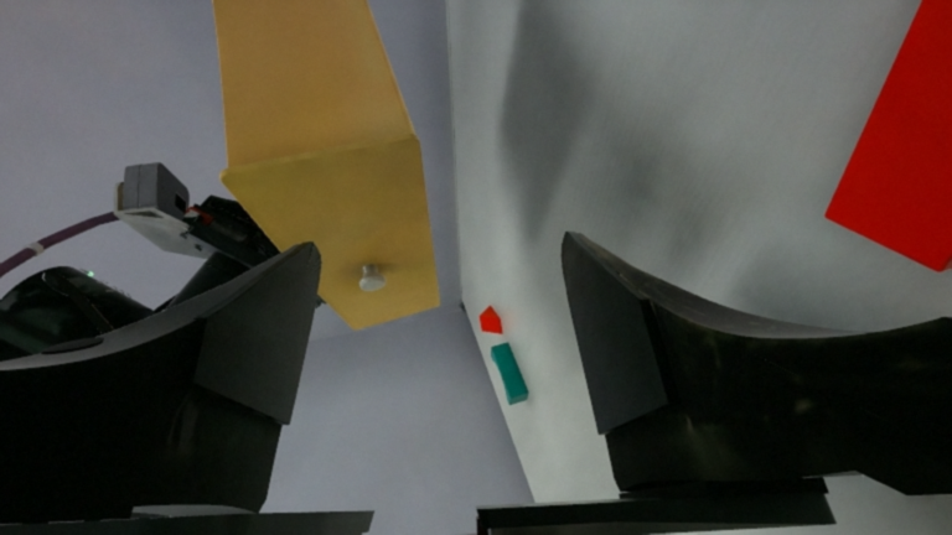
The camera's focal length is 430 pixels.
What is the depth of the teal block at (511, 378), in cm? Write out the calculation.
True size ≈ 7.9 cm
Edges: (498, 344), (520, 402)
Size in pixels = √((520 − 498)² + (402 − 344)²) = 62 px
Depth = focal length × true size / size in pixels = 430 × 7.9 / 62 = 54.8 cm
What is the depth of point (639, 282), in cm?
9.9
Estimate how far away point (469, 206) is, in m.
0.62
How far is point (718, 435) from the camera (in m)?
0.07
